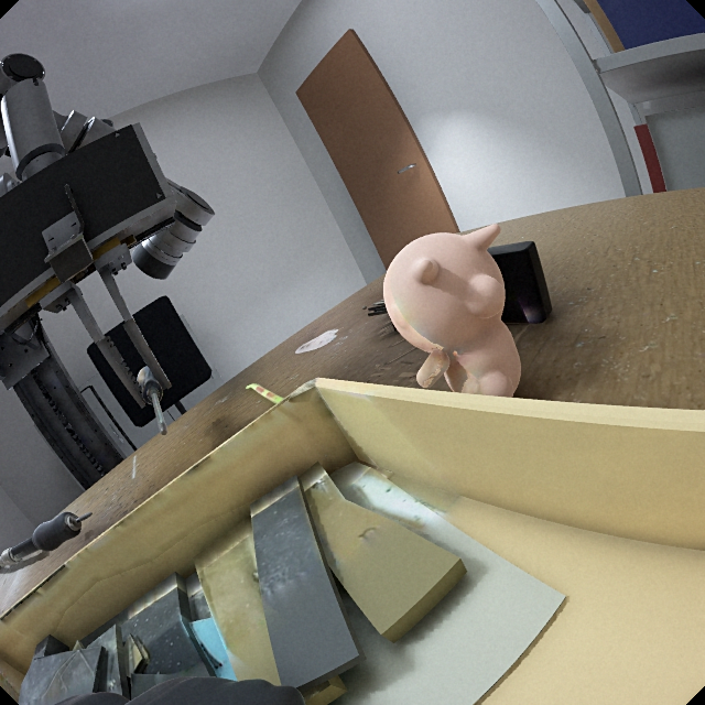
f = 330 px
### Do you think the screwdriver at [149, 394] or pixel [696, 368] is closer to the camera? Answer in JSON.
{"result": "pixel [696, 368]"}

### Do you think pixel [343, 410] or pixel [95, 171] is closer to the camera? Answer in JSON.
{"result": "pixel [343, 410]"}

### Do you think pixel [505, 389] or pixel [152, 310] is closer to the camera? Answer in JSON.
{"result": "pixel [505, 389]"}

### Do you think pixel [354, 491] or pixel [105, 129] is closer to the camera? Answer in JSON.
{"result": "pixel [354, 491]"}

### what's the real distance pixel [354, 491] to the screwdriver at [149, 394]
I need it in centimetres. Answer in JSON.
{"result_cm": 15.3}

